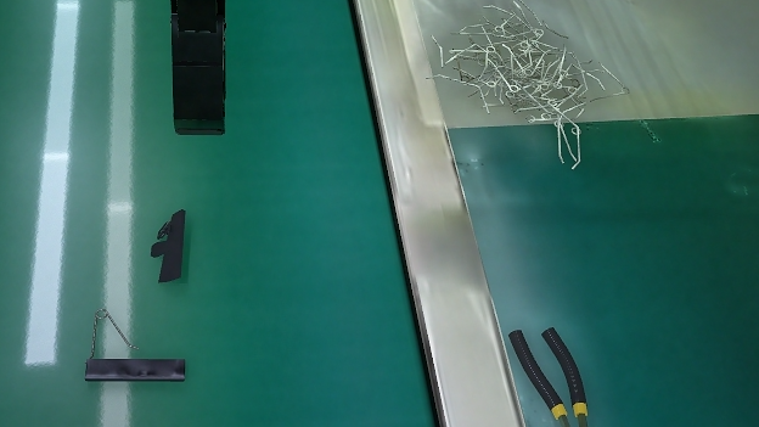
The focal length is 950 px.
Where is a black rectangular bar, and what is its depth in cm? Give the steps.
Position in the image: (117, 367)
Opposite edges: (85, 370), (184, 370)
Size in pixels = 184 - 85 = 99 px
True size: about 4.8 cm
Distance = focal length * true size / size in pixels = 950 * 4.8 / 99 = 46.1 cm
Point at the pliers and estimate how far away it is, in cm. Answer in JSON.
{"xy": [541, 380], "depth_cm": 47.8}
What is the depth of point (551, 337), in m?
0.49
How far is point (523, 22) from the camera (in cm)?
64.7
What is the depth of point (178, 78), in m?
0.46
